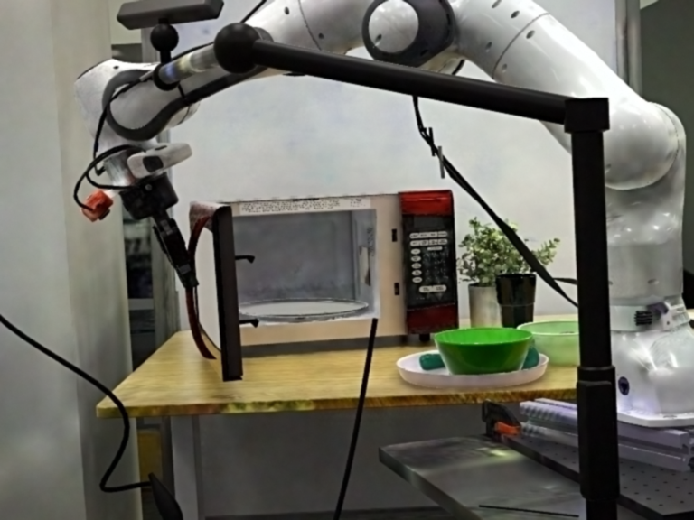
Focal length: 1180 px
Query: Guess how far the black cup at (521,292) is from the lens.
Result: It's roughly 213 centimeters from the lens.
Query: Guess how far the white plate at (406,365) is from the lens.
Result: It's roughly 197 centimeters from the lens.
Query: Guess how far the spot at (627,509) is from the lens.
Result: It's roughly 126 centimeters from the lens.
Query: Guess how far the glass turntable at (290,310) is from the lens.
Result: It's roughly 234 centimeters from the lens.
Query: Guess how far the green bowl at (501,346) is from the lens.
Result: It's roughly 179 centimeters from the lens.
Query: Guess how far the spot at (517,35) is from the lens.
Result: It's roughly 150 centimeters from the lens.
